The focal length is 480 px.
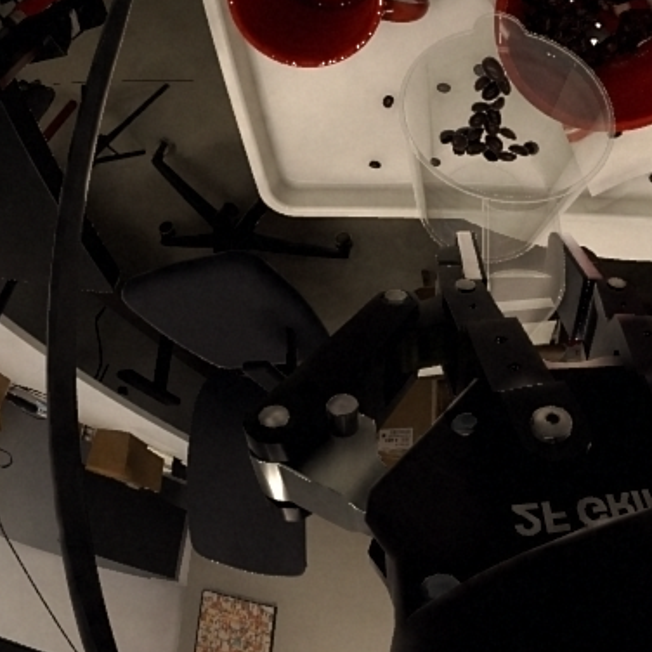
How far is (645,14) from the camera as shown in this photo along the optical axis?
22.6 centimetres

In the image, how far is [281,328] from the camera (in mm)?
1280

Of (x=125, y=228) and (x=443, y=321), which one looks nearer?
(x=443, y=321)

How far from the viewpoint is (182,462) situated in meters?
1.83

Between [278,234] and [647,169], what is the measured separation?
4.710 feet

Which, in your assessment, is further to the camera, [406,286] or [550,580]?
[406,286]

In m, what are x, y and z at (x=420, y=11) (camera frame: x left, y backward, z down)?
(-0.050, -0.234, -0.182)

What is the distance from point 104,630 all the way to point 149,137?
156.1 centimetres

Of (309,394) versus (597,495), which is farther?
(309,394)

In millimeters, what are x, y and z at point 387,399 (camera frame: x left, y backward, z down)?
(-15, -118, 18)

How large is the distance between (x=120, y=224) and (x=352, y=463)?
1.95 meters

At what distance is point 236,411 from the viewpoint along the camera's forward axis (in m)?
1.46

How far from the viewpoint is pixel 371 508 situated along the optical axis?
7.2 cm

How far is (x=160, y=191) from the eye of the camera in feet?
5.22

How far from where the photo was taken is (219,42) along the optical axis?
30.9cm

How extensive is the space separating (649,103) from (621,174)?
0.11 m

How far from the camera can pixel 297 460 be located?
8.6cm
